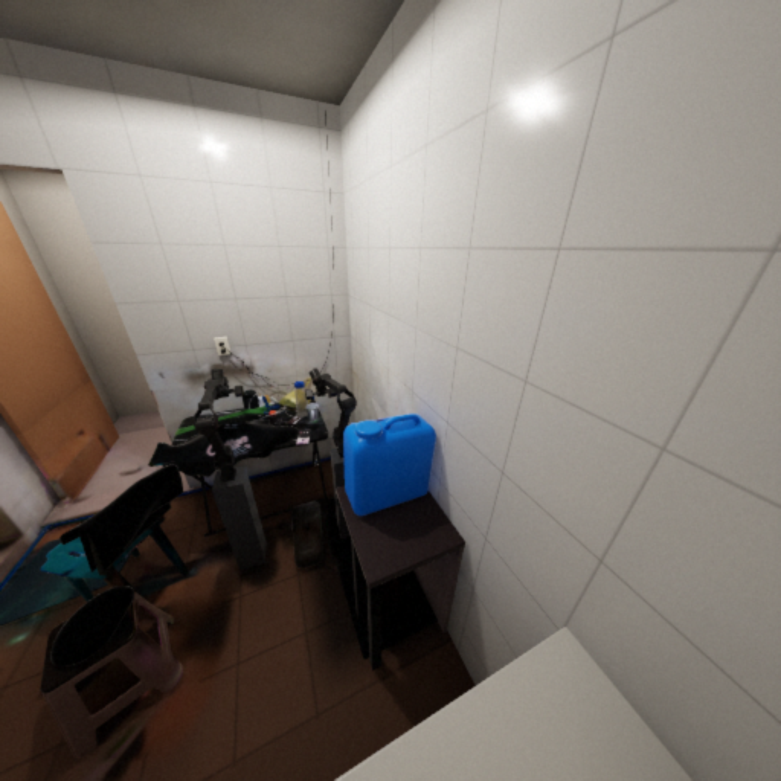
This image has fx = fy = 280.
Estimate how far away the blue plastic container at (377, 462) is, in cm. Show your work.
True span ≈ 37.6 cm
Opposite edges: (345, 471), (433, 456)
Span in the image = sqrt((433 - 345)^2 + (471 - 456)^2) = 89 px
Distance = focal length * true span / span in the image = 280 * 37.6 / 89 = 118.3 cm
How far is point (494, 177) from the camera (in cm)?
71.0
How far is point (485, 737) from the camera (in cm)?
55.7
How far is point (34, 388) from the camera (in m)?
1.92
